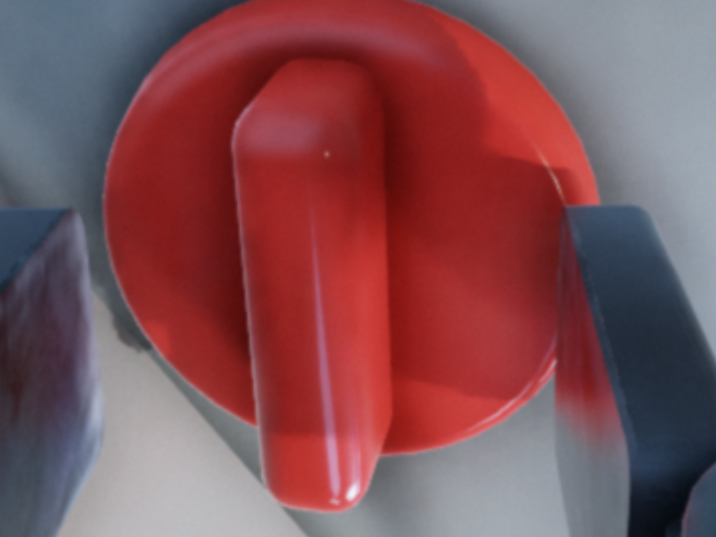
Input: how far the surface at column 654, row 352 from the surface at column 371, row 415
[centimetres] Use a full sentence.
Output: The surface at column 654, row 352 and the surface at column 371, row 415 sit about 3.6 centimeters from each other.
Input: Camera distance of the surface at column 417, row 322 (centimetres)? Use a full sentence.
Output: Relative to the camera, the surface at column 417, row 322 sits at a depth of 10.2 centimeters.
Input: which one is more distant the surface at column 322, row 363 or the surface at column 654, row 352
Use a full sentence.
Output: Of the two, the surface at column 322, row 363 and the surface at column 654, row 352, the farther is the surface at column 322, row 363.
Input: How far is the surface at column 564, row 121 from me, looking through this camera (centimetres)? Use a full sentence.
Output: The distance from the camera to the surface at column 564, row 121 is 9.6 centimeters.
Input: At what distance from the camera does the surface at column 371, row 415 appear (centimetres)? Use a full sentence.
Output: The range from the camera to the surface at column 371, row 415 is 9.9 centimeters.
